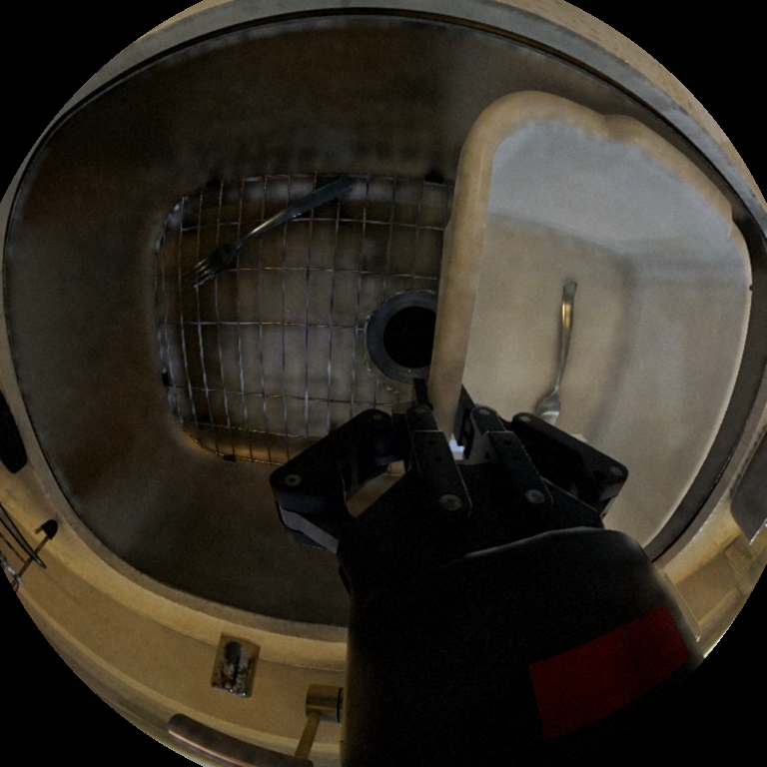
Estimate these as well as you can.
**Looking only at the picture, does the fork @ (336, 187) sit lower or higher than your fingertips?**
Higher

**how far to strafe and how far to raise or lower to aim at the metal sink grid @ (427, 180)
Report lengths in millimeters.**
Right 13 mm, up 165 mm

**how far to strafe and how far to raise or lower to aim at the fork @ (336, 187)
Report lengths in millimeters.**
Left 78 mm, up 156 mm

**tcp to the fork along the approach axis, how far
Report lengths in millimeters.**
143 mm

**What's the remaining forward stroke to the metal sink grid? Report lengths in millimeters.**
149 mm

